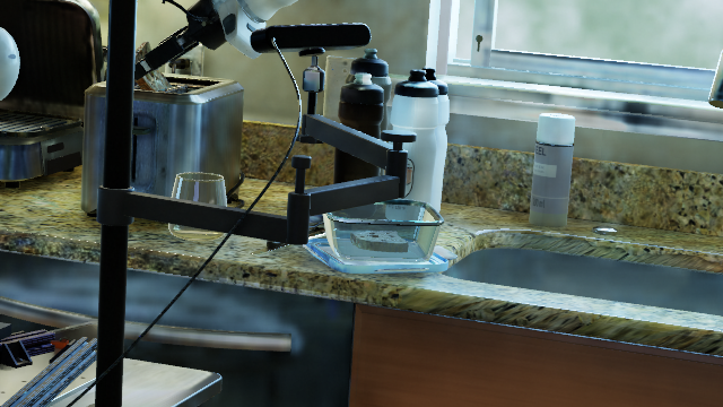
Operator: Guess how far point (x=663, y=268) is from the lens.
Robot: Approx. 2.64 metres.
Operator: Depth to point (x=44, y=314), please.
Robot: Approx. 2.38 metres.
Operator: Find the distance between point (x=462, y=197) and point (x=678, y=146).
Robot: Approx. 0.37 metres.
